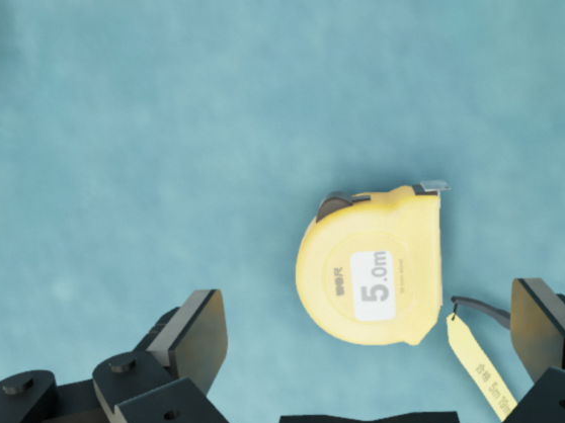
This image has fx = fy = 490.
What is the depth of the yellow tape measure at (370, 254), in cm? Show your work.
Physical size: about 6.5 cm
Opposite edges: (364, 344), (375, 192)
Apparent size = sqrt((375 - 364)^2 + (344 - 192)^2) = 152 px
Depth = focal length * physical size / apparent size = 490 * 6.5 / 152 = 21.0 cm
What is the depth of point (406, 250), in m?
0.20
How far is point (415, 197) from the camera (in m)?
0.19
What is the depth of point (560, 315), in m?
0.12
